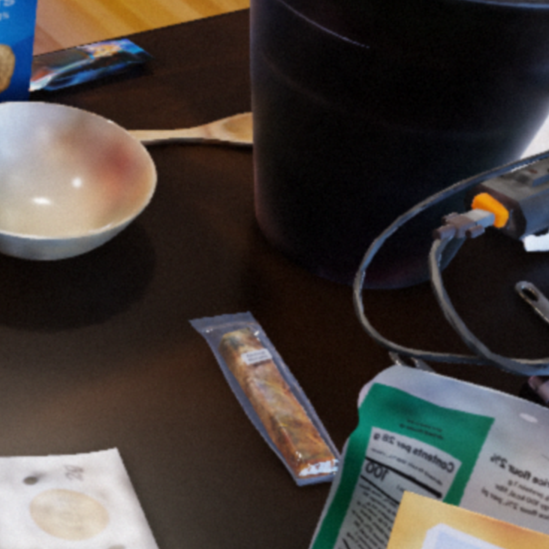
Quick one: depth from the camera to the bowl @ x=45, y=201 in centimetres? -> 88.4 cm
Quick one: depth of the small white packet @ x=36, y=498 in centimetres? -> 67.3 cm
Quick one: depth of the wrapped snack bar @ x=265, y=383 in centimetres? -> 75.7 cm
